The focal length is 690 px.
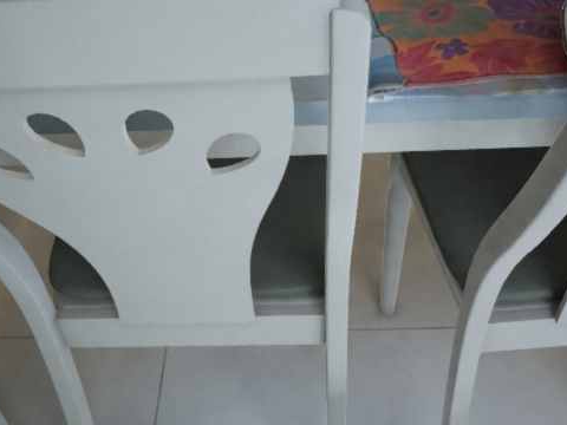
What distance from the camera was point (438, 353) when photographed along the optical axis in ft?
4.221

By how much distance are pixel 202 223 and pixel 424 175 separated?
0.404 meters

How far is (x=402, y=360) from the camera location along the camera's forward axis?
1.279m

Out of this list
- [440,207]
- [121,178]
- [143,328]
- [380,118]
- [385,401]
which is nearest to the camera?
[121,178]

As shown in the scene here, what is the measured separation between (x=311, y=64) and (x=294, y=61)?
1.1 centimetres

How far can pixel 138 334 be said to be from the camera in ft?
2.754

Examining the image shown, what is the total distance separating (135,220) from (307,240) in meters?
0.292

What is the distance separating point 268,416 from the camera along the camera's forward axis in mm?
1209

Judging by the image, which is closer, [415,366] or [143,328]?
[143,328]

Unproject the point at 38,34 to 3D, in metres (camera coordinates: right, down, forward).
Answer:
(-0.147, -0.107, 0.410)

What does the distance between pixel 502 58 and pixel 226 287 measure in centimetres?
37.0

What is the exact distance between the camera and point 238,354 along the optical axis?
4.277 feet

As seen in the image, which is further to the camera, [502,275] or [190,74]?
[502,275]

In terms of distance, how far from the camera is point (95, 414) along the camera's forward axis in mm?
1225

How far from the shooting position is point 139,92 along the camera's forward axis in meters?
0.458

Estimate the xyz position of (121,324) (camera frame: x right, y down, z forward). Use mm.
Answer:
(-196, 135, 825)

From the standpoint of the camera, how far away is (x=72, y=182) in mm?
550

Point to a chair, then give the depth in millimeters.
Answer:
(260,274), 827 millimeters
